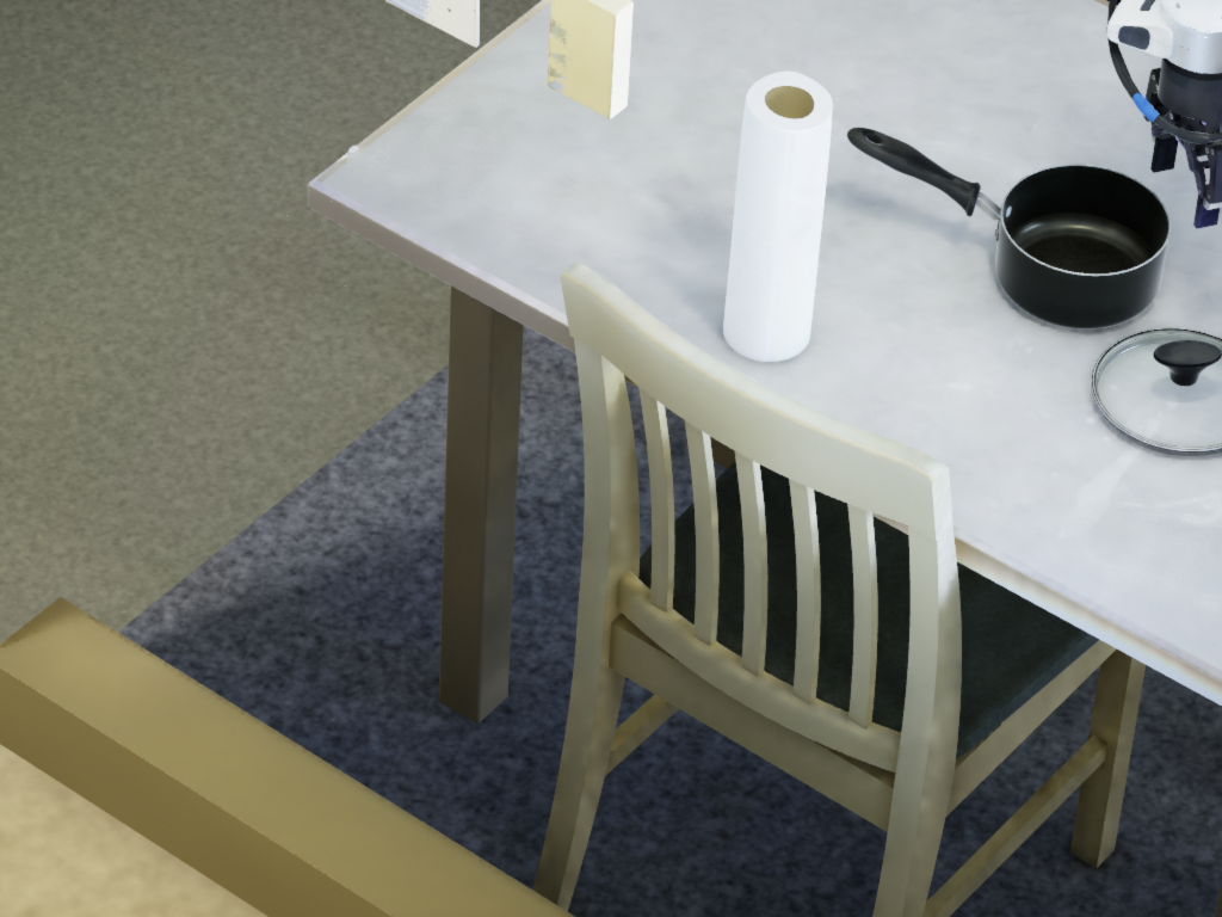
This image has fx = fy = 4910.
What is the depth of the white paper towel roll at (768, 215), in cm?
457.9
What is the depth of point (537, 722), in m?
5.348
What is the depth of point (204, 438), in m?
5.650
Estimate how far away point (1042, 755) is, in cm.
534.6
